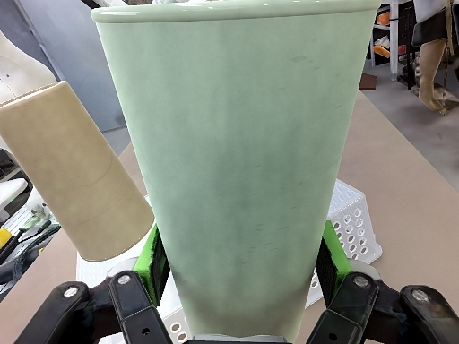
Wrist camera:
Counting only the direction the gripper points, the brown cup at (50,141) is ahead of the jaw tips by 8.0 centimetres.
Judging by the wrist camera, the tool tip reaches alignment with the brown cup at (50,141) by moving up.
Horizontally, the brown cup at (50,141) is offset from the gripper to the left.
